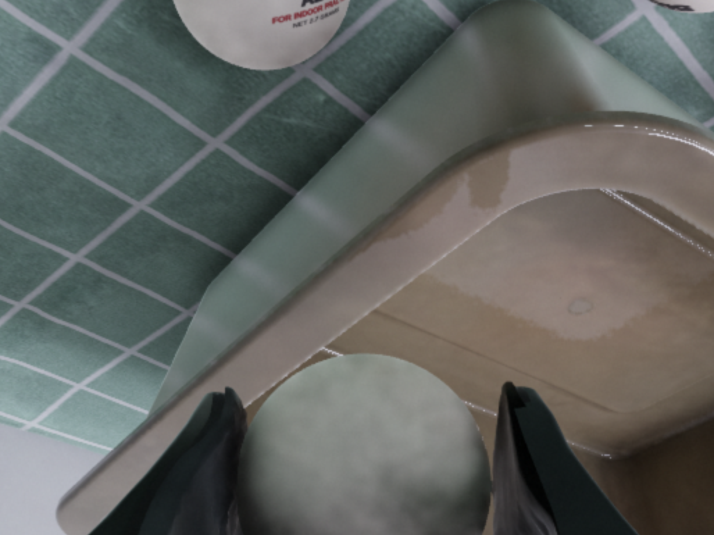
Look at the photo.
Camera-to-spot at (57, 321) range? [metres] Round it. 0.32
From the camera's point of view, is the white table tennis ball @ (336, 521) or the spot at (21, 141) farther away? spot at (21, 141)
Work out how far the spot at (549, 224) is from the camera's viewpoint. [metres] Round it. 0.27
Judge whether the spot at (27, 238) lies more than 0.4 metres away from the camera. No.
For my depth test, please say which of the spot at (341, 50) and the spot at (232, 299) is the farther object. spot at (232, 299)
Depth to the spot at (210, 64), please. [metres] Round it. 0.23
